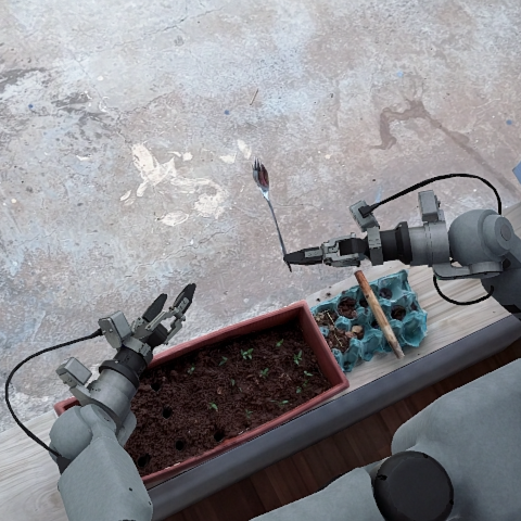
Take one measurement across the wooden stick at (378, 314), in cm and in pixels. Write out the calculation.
Real size ≈ 19.4 cm
Opposite edges: (357, 271), (401, 359)
Size in pixels = √((401 - 357)² + (359 - 271)²) = 98 px
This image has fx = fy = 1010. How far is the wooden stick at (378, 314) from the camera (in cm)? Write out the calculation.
Depth = focal length · real size / size in pixels = 1010 · 19.4 / 98 = 199.9 cm
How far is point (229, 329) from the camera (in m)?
1.81
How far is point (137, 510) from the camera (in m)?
1.29
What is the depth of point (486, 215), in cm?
154.7
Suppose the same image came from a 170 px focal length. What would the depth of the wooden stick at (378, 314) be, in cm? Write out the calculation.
Depth = focal length · real size / size in pixels = 170 · 19.4 / 98 = 33.7 cm
